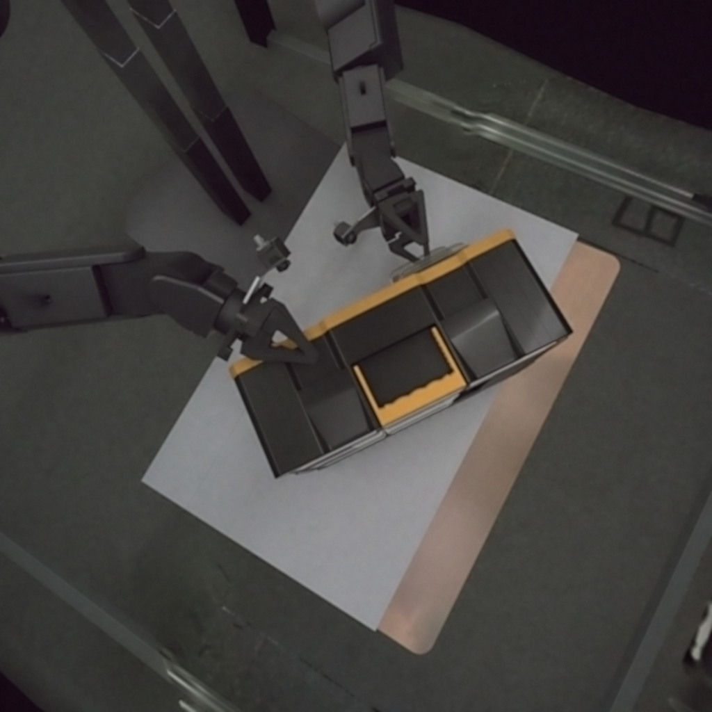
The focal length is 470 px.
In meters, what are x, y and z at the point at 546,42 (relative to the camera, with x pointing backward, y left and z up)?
(-1.531, -0.623, 1.026)

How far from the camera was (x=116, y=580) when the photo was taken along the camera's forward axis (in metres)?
1.46

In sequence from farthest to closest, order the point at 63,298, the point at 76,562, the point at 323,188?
1. the point at 76,562
2. the point at 323,188
3. the point at 63,298

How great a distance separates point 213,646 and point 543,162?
185.2 centimetres

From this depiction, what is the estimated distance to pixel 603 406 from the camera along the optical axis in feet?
4.58

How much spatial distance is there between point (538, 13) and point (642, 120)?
1.611 feet

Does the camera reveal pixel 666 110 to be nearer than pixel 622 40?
No

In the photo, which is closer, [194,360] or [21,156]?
[194,360]

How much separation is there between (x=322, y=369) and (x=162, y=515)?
3.881ft

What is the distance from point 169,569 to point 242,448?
0.84 metres

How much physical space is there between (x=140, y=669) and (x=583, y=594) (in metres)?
1.31

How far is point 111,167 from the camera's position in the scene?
1767mm

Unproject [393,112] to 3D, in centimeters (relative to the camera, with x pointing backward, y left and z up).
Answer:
(-167.7, -13.6, 87.5)

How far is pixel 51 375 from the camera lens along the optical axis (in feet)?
5.32

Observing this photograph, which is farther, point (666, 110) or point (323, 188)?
point (666, 110)

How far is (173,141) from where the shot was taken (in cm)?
102.9

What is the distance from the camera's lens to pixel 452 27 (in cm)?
172.1

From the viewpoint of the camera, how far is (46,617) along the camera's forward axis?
1456 millimetres

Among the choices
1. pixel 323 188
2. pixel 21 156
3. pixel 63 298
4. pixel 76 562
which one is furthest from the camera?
pixel 21 156

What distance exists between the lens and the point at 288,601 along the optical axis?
1386mm

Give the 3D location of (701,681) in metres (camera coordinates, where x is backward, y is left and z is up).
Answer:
(-1.230, -0.911, -0.858)

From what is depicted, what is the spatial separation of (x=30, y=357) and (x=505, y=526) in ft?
5.51

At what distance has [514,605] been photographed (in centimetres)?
131.6
